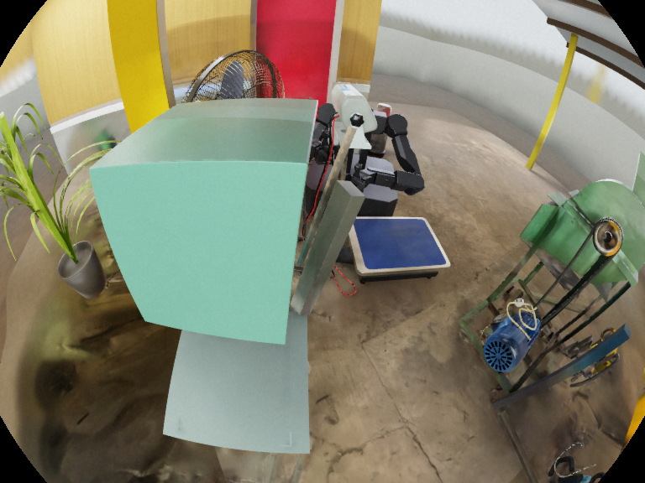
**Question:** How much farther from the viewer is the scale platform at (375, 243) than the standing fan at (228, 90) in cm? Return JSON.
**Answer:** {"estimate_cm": 72.9}

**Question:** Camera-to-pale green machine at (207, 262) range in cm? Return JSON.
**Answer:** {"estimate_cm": 27.9}

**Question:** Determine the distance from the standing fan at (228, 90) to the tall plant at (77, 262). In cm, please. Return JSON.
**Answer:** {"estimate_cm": 131.3}

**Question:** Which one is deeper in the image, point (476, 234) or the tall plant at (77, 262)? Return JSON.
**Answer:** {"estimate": "point (476, 234)"}

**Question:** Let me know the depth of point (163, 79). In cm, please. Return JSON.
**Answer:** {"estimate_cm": 46.8}

